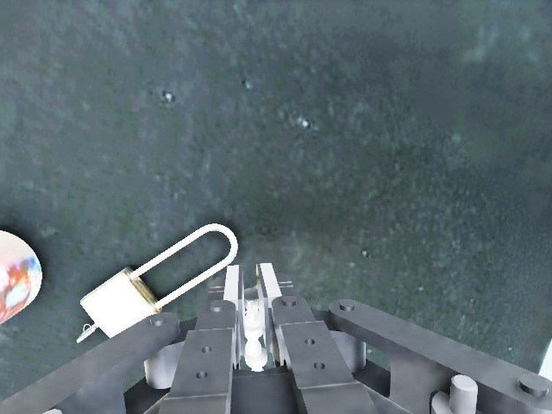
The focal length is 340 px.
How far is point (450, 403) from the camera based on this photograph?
3.08 inches

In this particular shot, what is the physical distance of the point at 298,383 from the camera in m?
0.070

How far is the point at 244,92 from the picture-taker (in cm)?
20.7

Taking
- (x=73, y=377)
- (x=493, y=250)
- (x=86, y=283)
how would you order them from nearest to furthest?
(x=73, y=377)
(x=86, y=283)
(x=493, y=250)

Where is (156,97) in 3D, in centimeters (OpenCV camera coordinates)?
(-7.3, -6.7, 20.3)

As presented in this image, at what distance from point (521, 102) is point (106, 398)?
0.877 ft

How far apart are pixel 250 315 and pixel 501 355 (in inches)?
8.39

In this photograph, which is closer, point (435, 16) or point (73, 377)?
point (73, 377)

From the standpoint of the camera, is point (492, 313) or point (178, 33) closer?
point (178, 33)

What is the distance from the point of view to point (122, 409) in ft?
0.283

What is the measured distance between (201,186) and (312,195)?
72 millimetres

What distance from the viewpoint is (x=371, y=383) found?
0.341ft

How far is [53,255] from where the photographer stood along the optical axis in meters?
0.216

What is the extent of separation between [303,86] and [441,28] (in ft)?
0.294

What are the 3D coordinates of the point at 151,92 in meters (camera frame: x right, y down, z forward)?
(-0.076, -0.069, 0.202)

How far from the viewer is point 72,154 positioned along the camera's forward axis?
205 mm

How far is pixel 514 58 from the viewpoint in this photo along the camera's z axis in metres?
0.217
